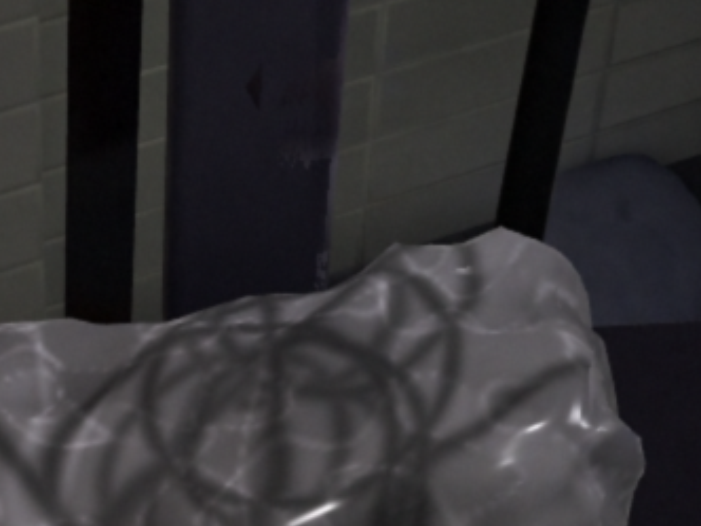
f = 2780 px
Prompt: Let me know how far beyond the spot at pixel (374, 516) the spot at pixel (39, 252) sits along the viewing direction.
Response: About 105 cm further away.

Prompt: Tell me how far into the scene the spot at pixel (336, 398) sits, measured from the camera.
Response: 94 cm from the camera.

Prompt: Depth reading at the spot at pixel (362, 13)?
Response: That's 219 cm.

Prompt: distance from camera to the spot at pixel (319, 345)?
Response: 96 cm, roughly.

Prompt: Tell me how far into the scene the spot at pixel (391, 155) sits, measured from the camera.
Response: 232 cm from the camera.

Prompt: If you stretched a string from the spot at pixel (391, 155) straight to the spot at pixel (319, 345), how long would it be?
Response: Just about 137 cm.

